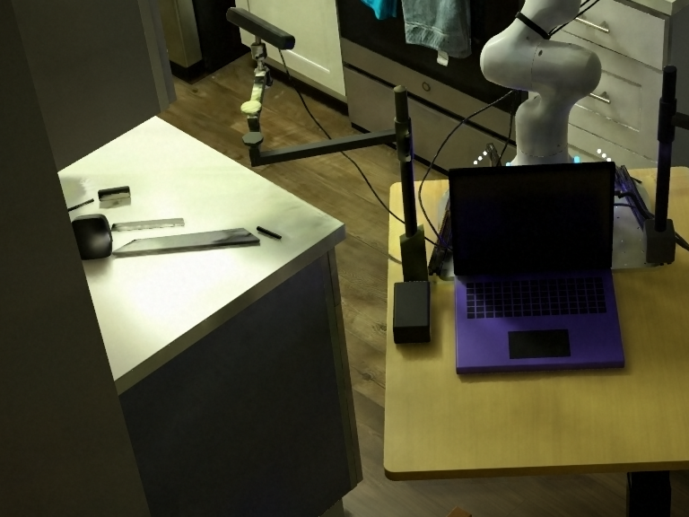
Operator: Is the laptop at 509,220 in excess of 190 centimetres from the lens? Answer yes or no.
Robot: Yes.
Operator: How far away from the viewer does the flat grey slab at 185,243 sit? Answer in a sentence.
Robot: The distance between the lens and the flat grey slab at 185,243 is 300 centimetres.
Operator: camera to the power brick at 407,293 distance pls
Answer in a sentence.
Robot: From where the picture was taken, the power brick at 407,293 is about 302 centimetres away.
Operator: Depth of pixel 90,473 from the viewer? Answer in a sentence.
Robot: The z-distance from the camera to pixel 90,473 is 261 centimetres.
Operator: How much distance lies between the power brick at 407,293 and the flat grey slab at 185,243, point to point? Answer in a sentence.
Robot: The actual distance between the power brick at 407,293 and the flat grey slab at 185,243 is close to 47 centimetres.
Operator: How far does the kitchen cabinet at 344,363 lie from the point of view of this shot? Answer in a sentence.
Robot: The camera is separated from the kitchen cabinet at 344,363 by 327 centimetres.
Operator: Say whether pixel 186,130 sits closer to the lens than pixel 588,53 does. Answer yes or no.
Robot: No.
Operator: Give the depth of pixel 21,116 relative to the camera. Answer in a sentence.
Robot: Pixel 21,116 has a depth from the camera of 217 centimetres.
